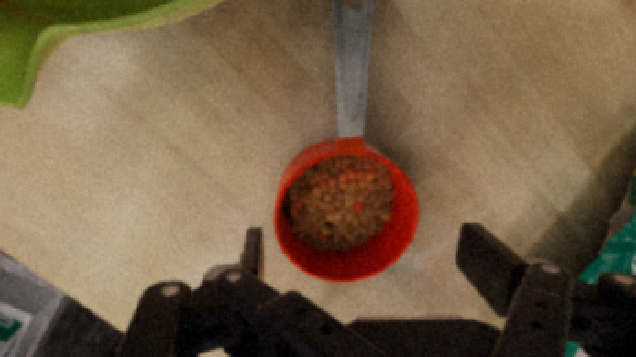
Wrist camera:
Quick sanity check: is the small red measuring cup at (338, 222) closer than 0.79 inches to the end effector tips? Return a boolean.
Answer: False
Which side of the fingers is the spot at (398, 105) on, and how far over? A rough figure will do.
Answer: Right by 1 inch
gripper pushed 0.8 inches where it points... still short of the spot at (497, 182)? Return a boolean.
Answer: True
The spot at (497, 182) sits on which side of the fingers, left or right?
Answer: Right
How much reach is still needed along the approach axis to get level with the spot at (398, 105)? A rough figure will do.
Answer: 2 inches
